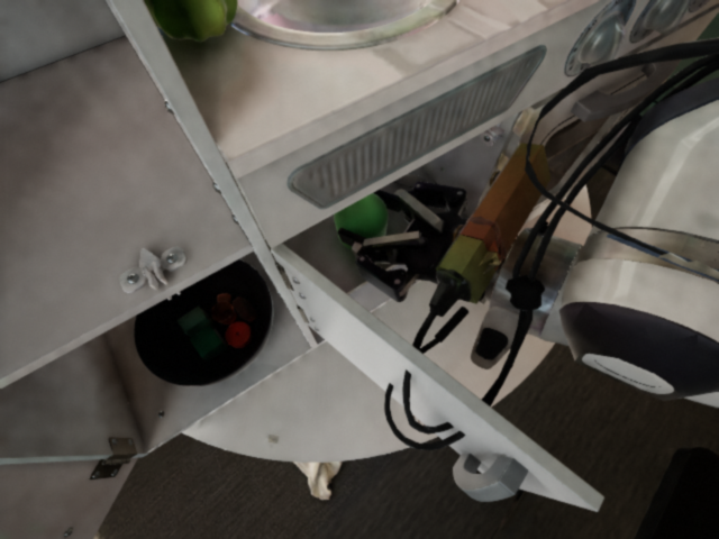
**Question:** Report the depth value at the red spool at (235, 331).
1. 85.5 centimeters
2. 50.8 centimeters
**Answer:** 2. 50.8 centimeters

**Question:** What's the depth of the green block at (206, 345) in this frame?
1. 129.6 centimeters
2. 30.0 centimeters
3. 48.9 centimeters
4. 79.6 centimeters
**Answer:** 3. 48.9 centimeters

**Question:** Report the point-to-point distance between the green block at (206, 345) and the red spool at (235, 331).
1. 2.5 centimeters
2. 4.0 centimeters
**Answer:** 2. 4.0 centimeters

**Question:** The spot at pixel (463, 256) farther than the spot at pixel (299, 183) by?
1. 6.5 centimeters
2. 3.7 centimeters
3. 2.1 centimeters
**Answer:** 2. 3.7 centimeters

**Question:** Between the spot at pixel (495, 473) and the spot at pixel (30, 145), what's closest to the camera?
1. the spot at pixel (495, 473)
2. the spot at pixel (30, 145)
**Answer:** 1. the spot at pixel (495, 473)

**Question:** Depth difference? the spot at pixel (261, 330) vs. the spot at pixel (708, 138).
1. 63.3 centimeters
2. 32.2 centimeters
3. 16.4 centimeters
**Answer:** 2. 32.2 centimeters

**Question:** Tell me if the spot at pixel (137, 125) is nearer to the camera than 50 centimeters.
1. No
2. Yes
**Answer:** 2. Yes

